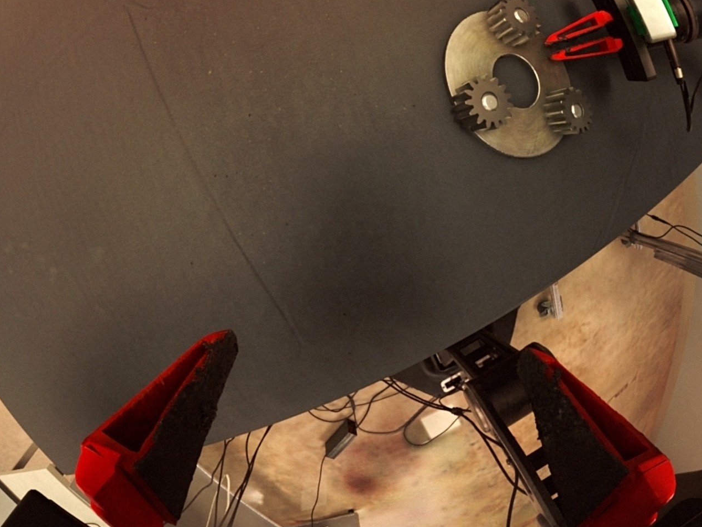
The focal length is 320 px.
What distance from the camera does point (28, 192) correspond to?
194 mm

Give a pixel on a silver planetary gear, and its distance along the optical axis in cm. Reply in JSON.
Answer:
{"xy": [564, 124], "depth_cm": 21.0}

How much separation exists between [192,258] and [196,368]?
0.625ft

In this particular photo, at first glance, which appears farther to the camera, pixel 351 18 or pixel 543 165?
pixel 543 165

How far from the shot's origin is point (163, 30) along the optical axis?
0.178 meters

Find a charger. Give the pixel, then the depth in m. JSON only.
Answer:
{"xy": [339, 443], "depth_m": 1.335}

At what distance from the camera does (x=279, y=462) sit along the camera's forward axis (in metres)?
1.466

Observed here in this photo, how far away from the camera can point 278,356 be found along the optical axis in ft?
0.881

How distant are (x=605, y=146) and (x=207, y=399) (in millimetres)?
390

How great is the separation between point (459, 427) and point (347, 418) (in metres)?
0.652

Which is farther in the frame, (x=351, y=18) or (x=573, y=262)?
(x=573, y=262)

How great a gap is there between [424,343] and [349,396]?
3.960 feet

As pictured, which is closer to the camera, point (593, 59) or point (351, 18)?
point (351, 18)

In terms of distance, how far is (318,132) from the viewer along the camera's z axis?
0.220 meters

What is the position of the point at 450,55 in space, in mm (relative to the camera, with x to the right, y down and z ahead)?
(79, -164, 203)

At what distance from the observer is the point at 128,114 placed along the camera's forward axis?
0.195m

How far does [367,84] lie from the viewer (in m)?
0.213

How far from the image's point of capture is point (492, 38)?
200 mm

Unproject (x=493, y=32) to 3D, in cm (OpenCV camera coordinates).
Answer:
(12.1, -19.5, 19.8)
